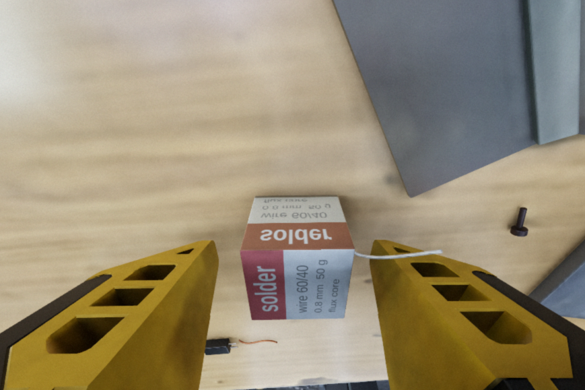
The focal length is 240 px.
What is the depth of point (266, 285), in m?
0.079
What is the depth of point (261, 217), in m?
0.086
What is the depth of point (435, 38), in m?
0.071
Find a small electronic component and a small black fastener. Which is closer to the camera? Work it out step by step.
Small electronic component: at (225, 343), depth ~ 15.0 cm
Small black fastener: at (515, 230), depth ~ 10.8 cm
Depths: 10.8 < 15.0
Closer: small black fastener
